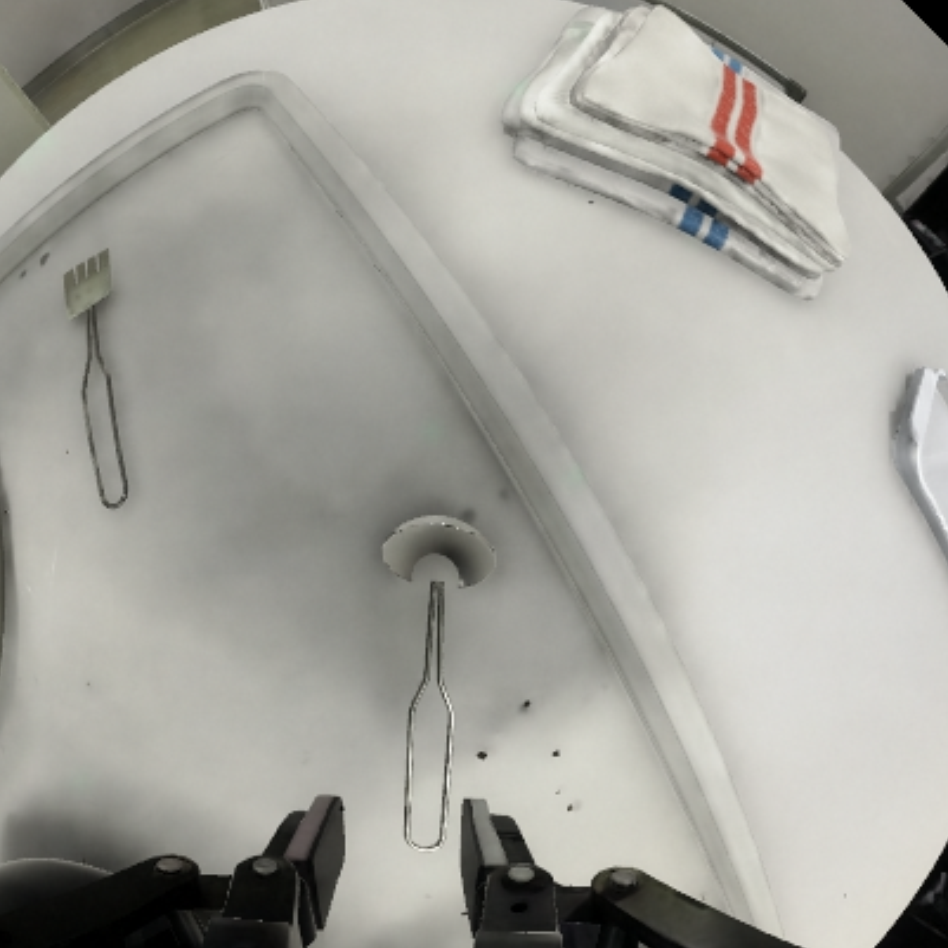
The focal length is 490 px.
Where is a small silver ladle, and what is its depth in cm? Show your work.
Pixel: (466, 540)
Edges: (385, 542), (496, 557)
Size in the image = sqrt((496 - 385)^2 + (557 - 542)^2) = 112 px
Physical size ≈ 3.7 cm
Distance from the camera = focal length * physical size / size in the image = 490 * 3.7 / 112 = 16.2 cm
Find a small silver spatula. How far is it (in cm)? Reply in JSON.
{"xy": [86, 301], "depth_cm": 18.1}
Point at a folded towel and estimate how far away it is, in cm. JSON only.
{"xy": [639, 109], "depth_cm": 14.2}
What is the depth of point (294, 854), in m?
0.08
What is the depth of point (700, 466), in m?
0.18
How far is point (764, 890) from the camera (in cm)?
13.0
